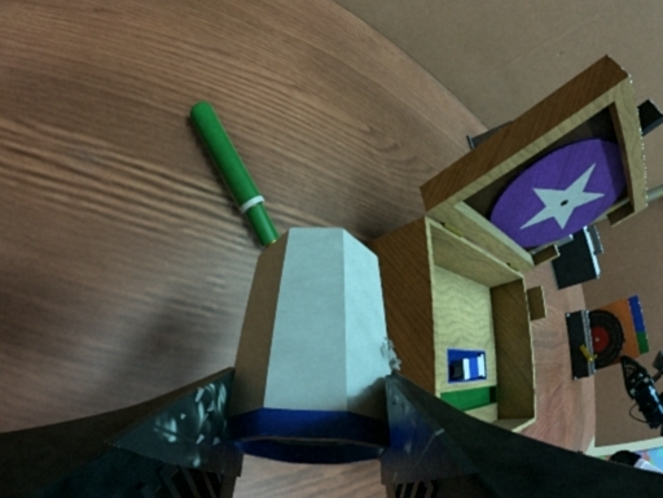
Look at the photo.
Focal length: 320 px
Pick the nearer of the water pot seen at (333,314) and the green cylinder seen at (236,187). Answer: water pot
Determine whether the paint box seen at (457,318) or the record case seen at (576,346) is closer to the camera. Answer: paint box
Seen from the camera, which is farther off, pixel (500,77) or the purple disc seen at (548,204)? Answer: pixel (500,77)
How far does pixel (211,272) lie from the point of view of this shot? Give it in millimeters. Answer: 154
What's the camera depth reading for pixel (61,274)? Give it in millimeters. Answer: 106
